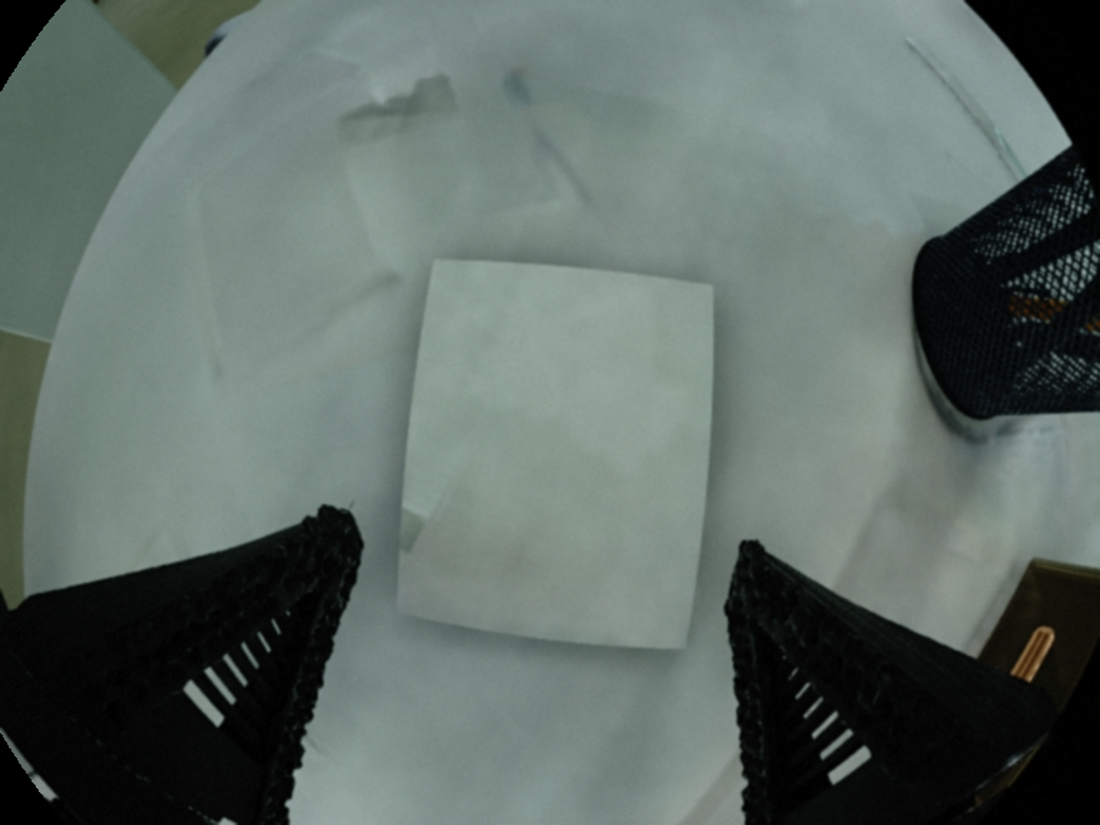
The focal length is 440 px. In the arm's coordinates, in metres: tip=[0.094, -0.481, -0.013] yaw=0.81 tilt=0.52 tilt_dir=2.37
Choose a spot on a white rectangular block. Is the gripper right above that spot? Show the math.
White rectangular block: at (567, 461)
Spot straight below the gripper: (543, 545)
Error right in the image ≈ 0.005 m
Error up in the image ≈ 0.021 m
Image right, in the arm's axes = (cos(yaw), sin(yaw)) = (cos(0.81), sin(0.81)) = (0.689, 0.724)
Image up, in the arm's axes = (-sin(yaw), cos(yaw)) = (-0.724, 0.689)
Move = error right × image right + error up × image up = 0.005 × (0.689, 0.724) + 0.021 × (-0.724, 0.689) = (-0.012, 0.018) m
New position = tip + move = (0.094, -0.481) + (-0.012, 0.018) = (0.082, -0.463) m
Length of the move = √((-0.012)² + 0.018²) = 0.022 m
Lined up (within 0.02 m)? 0.022 ≥ 0.02, so no
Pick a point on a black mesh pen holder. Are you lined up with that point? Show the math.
Black mesh pen holder: at (938, 290)
Spot straight below the gripper: (543, 545)
Error right in the image ≈ 0.132 m
Error up in the image ≈ 0.087 m
Image right, in the arm's axes = (cos(yaw), sin(yaw)) = (cos(0.81), sin(0.81)) = (0.689, 0.724)
Image up, in the arm's axes = (-sin(yaw), cos(yaw)) = (-0.724, 0.689)
Move = error right × image right + error up × image up = 0.132 × (0.689, 0.724) + 0.087 × (-0.724, 0.689) = (0.028, 0.156) m
New position = tip + move = (0.094, -0.481) + (0.028, 0.156) = (0.122, -0.325) m
Length of the move = √(0.028² + 0.156²) = 0.158 m
Lined up (within 0.02 m)? 0.158 ≥ 0.02, so no
